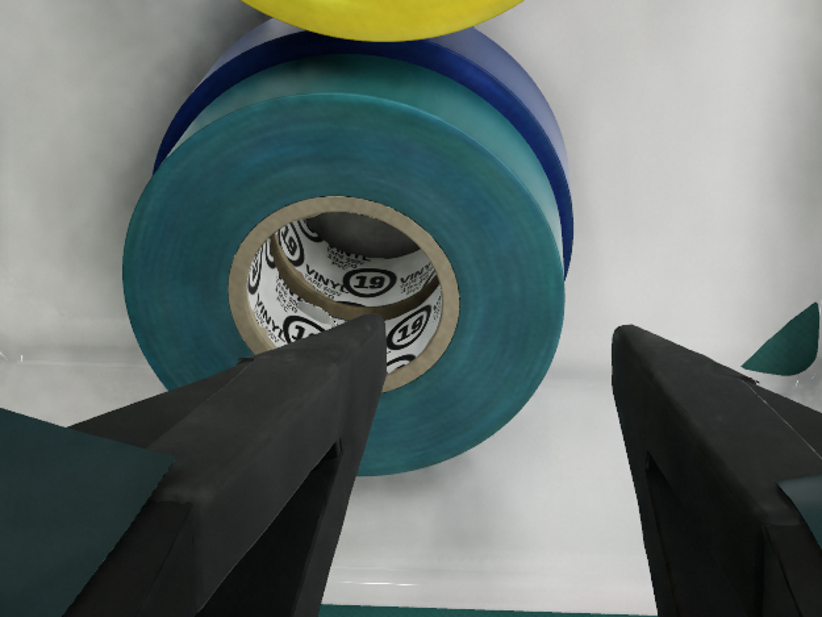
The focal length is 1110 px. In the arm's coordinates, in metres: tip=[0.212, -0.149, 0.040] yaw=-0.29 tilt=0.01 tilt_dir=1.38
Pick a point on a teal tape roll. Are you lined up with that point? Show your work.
Teal tape roll: pixel (453, 370)
Where the gripper would land: (500, 301)
Offset right in the image ≈ -0.008 m
Offset up in the image ≈ -0.014 m
Image right, in the arm's axes = (cos(yaw), sin(yaw)) = (cos(-0.29), sin(-0.29)) = (0.958, -0.286)
Image up, in the arm's axes = (-sin(yaw), cos(yaw)) = (0.286, 0.958)
Move = offset right × image right + offset up × image up = -0.008 × (0.958, -0.286) + (-0.014) × (0.286, 0.958) = (-0.012, -0.011) m
Goal = tip + move = (0.212, -0.149) + (-0.012, -0.011) = (0.200, -0.160) m
Distance to move = √((-0.012)² + (-0.011)²) = 0.016 m
Lined up (within 0.02 m)? 0.016 < 0.02, so yes
